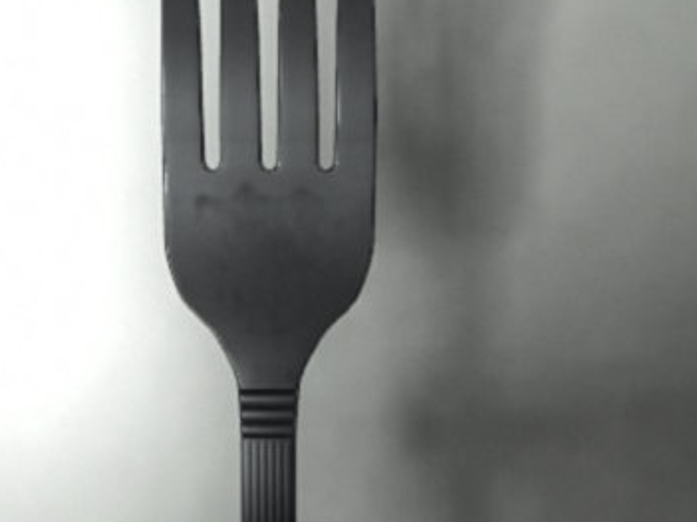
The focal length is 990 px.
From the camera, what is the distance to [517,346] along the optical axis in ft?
0.57

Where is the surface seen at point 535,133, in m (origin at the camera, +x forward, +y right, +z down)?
(0.168, 0.031, -0.021)

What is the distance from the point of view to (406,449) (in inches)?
7.01

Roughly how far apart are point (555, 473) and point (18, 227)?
0.10m

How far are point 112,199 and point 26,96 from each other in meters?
0.02

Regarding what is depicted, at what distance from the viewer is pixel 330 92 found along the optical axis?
166 millimetres

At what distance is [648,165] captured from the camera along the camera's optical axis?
17.0cm

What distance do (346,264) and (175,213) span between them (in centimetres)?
2.2

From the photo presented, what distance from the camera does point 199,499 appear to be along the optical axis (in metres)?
0.18

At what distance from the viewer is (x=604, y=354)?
176 millimetres

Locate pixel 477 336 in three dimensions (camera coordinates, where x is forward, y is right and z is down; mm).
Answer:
(174, 22, 13)

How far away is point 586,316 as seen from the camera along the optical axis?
174 millimetres

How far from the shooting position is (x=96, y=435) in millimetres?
176

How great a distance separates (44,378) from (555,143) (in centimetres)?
9.7
